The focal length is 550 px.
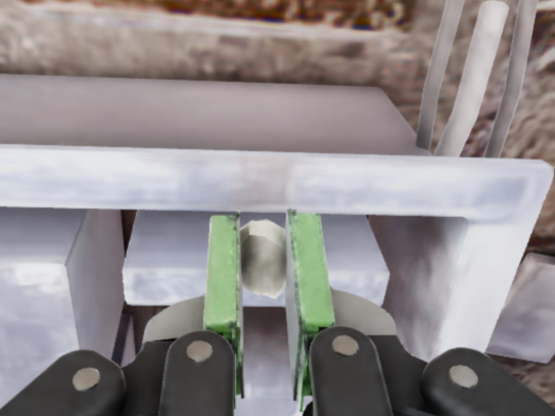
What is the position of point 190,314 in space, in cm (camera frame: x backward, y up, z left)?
(-10.8, -2.1, 1.7)

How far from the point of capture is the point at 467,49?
0.27m

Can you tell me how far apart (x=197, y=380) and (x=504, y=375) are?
0.05 m

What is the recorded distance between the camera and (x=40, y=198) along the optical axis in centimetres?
16.4

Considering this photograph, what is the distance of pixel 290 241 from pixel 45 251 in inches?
3.96

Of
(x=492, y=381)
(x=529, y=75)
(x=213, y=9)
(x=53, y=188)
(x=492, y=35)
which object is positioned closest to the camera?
(x=492, y=381)

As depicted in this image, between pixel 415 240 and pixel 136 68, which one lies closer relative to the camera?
pixel 415 240

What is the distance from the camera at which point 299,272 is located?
11.4 centimetres

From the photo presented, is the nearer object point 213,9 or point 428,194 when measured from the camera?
point 428,194

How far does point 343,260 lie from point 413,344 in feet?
0.20

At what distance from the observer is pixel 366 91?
0.901 ft

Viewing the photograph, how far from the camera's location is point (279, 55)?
26.8cm

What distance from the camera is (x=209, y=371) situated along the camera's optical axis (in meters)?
0.09

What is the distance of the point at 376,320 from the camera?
4.22 inches

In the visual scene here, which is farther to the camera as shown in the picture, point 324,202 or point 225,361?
point 324,202

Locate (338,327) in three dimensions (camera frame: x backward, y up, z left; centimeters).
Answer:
(-9.9, -2.2, -1.1)

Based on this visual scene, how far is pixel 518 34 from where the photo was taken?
0.657ft

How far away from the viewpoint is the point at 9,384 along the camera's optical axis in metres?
0.20

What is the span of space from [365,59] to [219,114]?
8.4 cm

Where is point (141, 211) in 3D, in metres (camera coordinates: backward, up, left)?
(-0.211, -0.001, 0.053)

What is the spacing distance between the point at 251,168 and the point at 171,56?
0.13 m

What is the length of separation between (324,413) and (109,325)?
0.19 meters

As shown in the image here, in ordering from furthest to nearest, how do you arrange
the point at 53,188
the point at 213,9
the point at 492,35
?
the point at 213,9 → the point at 492,35 → the point at 53,188
